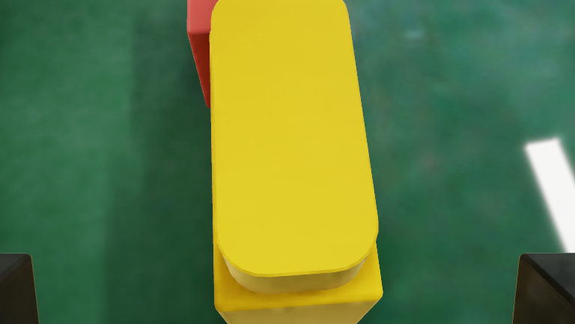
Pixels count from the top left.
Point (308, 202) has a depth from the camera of 90 millimetres.
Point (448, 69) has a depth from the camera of 166 millimetres.
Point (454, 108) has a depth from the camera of 161 millimetres.
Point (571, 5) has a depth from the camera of 176 millimetres.
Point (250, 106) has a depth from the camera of 97 millimetres.
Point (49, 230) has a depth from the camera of 145 millimetres.
